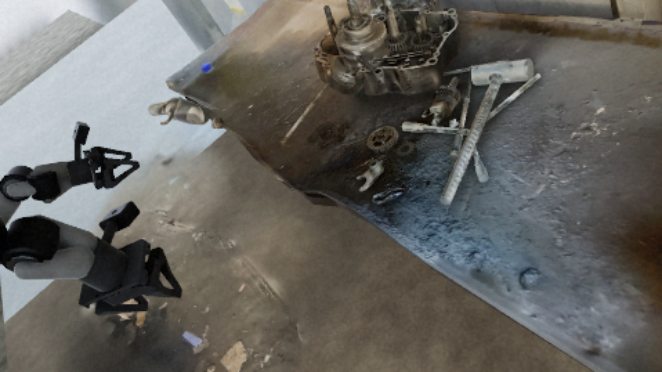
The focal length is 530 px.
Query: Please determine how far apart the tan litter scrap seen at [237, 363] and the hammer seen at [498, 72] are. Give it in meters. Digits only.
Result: 1.540
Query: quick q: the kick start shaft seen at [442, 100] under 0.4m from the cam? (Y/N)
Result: N.
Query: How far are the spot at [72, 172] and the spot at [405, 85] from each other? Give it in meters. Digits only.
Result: 0.735
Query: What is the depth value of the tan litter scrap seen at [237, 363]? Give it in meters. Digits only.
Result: 2.034
